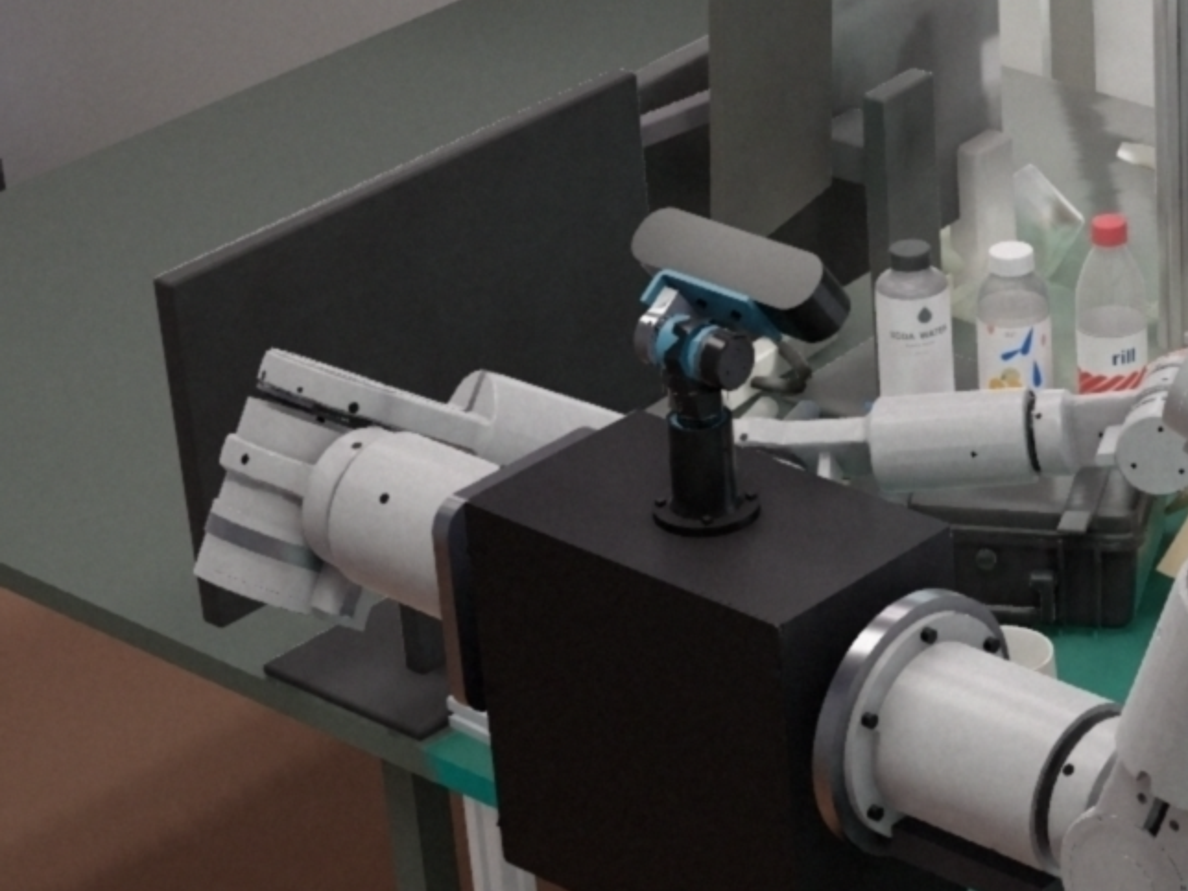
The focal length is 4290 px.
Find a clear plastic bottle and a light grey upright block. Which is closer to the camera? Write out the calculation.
Clear plastic bottle: pixel (1122, 321), depth ≈ 373.4 cm
Light grey upright block: pixel (987, 174), depth ≈ 428.5 cm
Comparison: 373.4 < 428.5
Answer: clear plastic bottle
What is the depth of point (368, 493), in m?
2.96
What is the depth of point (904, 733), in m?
2.67
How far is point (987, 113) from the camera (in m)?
4.30
